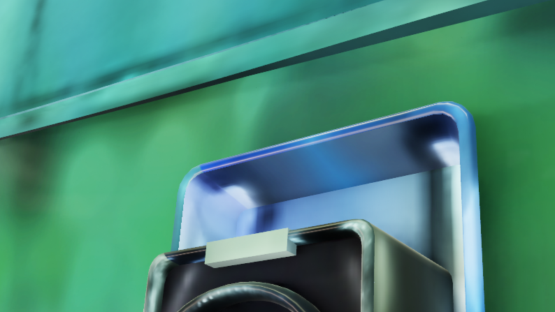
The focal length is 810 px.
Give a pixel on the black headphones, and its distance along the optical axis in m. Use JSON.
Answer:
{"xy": [244, 291], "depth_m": 0.555}

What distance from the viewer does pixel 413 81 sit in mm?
709

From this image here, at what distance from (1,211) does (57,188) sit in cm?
10.5

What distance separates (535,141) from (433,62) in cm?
12.7

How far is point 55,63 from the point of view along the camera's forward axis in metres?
1.05

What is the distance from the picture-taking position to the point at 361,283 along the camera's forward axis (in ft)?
1.69

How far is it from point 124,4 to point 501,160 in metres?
0.56

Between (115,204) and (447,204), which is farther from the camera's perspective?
(115,204)

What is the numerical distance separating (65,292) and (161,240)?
143mm

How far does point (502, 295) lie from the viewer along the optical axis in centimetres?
58.8

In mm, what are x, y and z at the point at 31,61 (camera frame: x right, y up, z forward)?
(-333, 128, 1094)

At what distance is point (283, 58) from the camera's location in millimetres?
801

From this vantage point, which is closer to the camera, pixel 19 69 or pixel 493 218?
pixel 493 218

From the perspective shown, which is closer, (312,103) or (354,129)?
(354,129)

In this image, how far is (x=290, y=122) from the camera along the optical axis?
0.78 m

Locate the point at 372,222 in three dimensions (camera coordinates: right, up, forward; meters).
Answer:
(0.079, -0.055, 0.675)

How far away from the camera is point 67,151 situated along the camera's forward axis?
0.98m

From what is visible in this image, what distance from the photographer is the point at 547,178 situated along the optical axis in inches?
23.67
